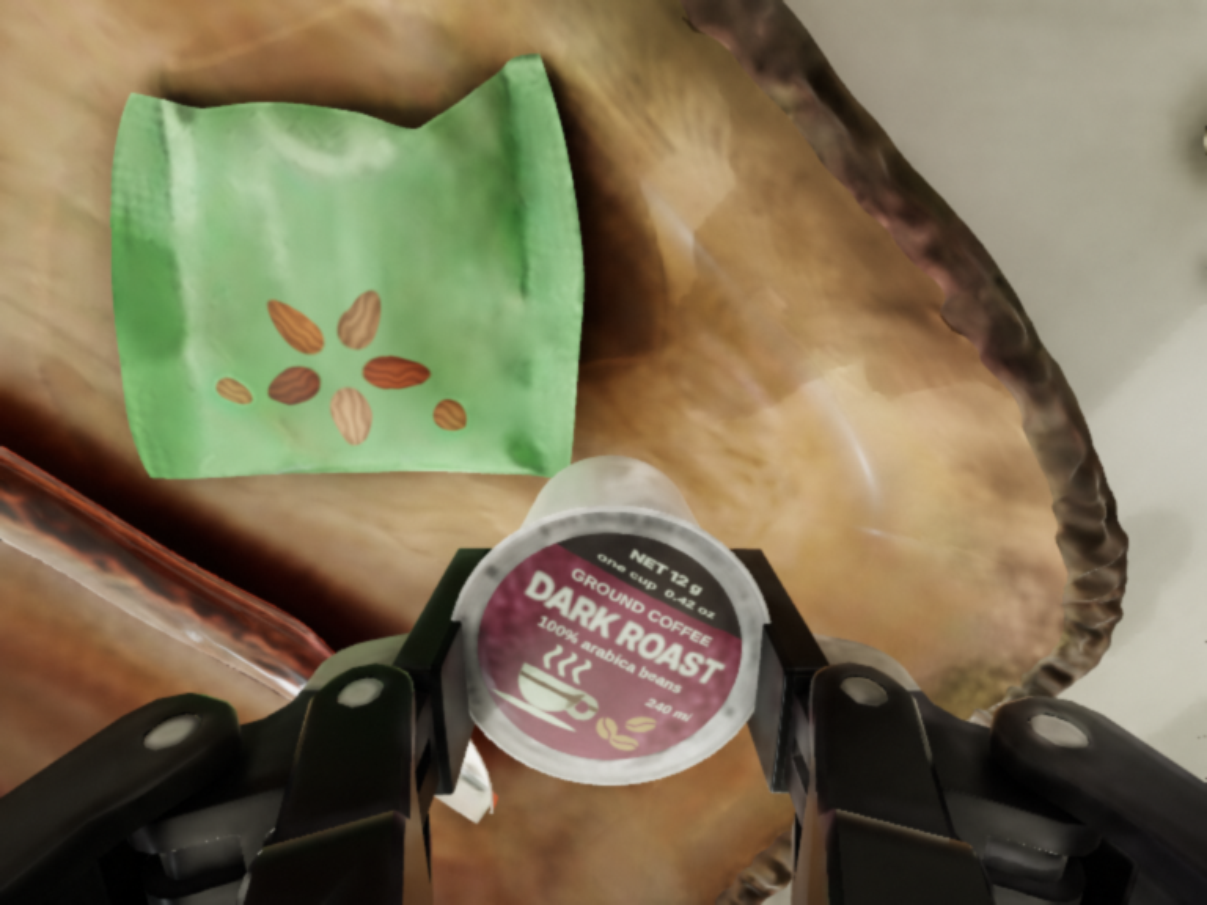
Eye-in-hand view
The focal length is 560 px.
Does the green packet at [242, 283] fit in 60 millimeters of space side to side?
No.
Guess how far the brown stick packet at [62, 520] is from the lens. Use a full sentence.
The camera is separated from the brown stick packet at [62, 520] by 138 millimeters.
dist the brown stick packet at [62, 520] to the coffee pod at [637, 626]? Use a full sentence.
Taking depth into account, the brown stick packet at [62, 520] and the coffee pod at [637, 626] are 149 millimeters apart.
